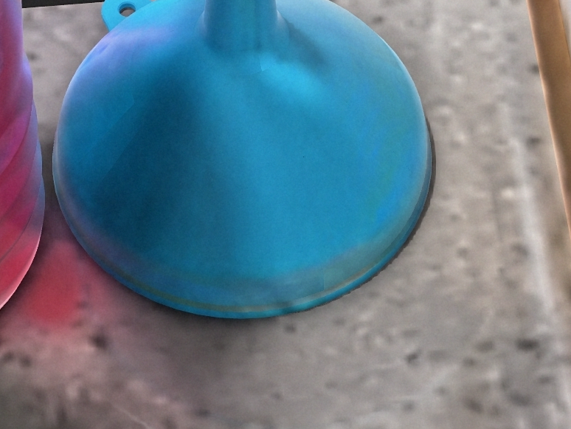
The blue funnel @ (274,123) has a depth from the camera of 56 cm.
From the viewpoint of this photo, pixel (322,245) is 57 cm away.
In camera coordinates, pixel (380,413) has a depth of 57 cm.
